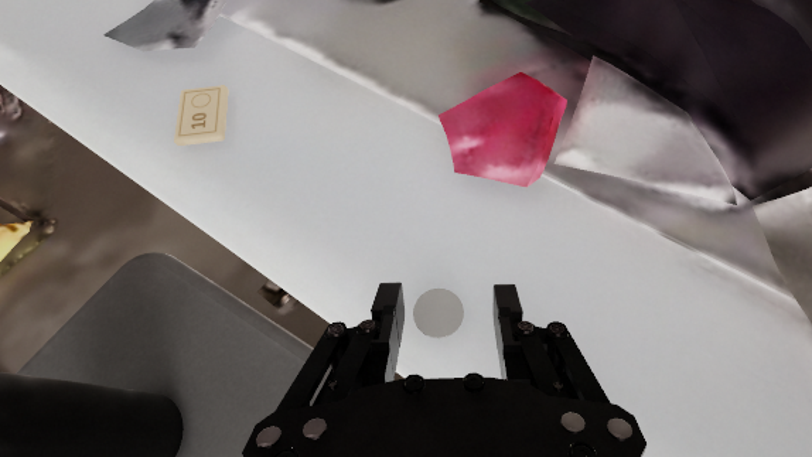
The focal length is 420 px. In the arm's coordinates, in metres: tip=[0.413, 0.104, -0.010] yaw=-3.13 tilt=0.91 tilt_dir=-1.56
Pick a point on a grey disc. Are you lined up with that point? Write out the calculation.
Grey disc: at (430, 313)
Spot straight below the gripper: (448, 317)
Error right in the image ≈ -0.008 m
Error up in the image ≈ 0.002 m
Image right, in the arm's axes = (cos(yaw), sin(yaw)) = (cos(-3.13), sin(-3.13)) = (-1.000, -0.012)
Image up, in the arm's axes = (-sin(yaw), cos(yaw)) = (0.012, -1.000)
Move = error right · image right + error up · image up = -0.008 · (-1.000, -0.012) + 0.002 · (0.012, -1.000) = (0.008, -0.002) m
Target = tip + move = (0.413, 0.104) + (0.008, -0.002) = (0.421, 0.102) m
Distance to move = √(0.008² + (-0.002)²) = 0.008 m
Lined up (within 0.02 m)? 0.008 < 0.02, so yes
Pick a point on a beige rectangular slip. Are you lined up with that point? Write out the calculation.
Beige rectangular slip: at (195, 111)
Spot straight below the gripper: (448, 317)
Error right in the image ≈ -0.142 m
Error up in the image ≈ 0.116 m
Image right, in the arm's axes = (cos(yaw), sin(yaw)) = (cos(-3.13), sin(-3.13)) = (-1.000, -0.012)
Image up, in the arm's axes = (-sin(yaw), cos(yaw)) = (0.012, -1.000)
Move = error right · image right + error up · image up = -0.142 · (-1.000, -0.012) + 0.116 · (0.012, -1.000) = (0.143, -0.114) m
Target = tip + move = (0.413, 0.104) + (0.143, -0.114) = (0.556, -0.010) m
Distance to move = √(0.143² + (-0.114)²) = 0.183 m
Lined up (within 0.02 m)? 0.183 ≥ 0.02, so no
